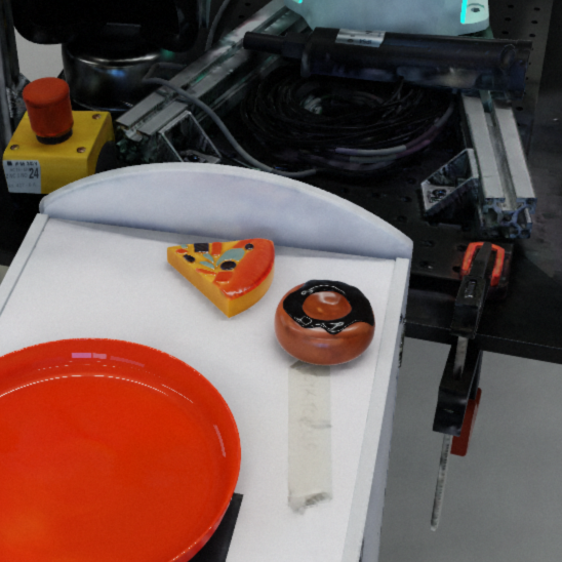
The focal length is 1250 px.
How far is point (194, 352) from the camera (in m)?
0.758
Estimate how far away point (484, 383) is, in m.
1.849
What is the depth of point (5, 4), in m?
1.058
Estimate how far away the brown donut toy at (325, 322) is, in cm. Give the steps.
Real size ≈ 6.0 cm
Edges: (274, 322), (375, 322)
Size in the image = 375 - 274 = 101 px
Distance from the camera = focal length · real size / size in the image = 1250 · 6.0 / 101 = 74.3 cm
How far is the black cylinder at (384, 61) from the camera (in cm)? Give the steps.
Real size ≈ 21.6 cm
Edges: (273, 54), (526, 70)
Size in the image = √((526 - 273)² + (70 - 54)²) = 254 px
Distance from the camera = focal length · real size / size in the image = 1250 · 21.6 / 254 = 106.3 cm
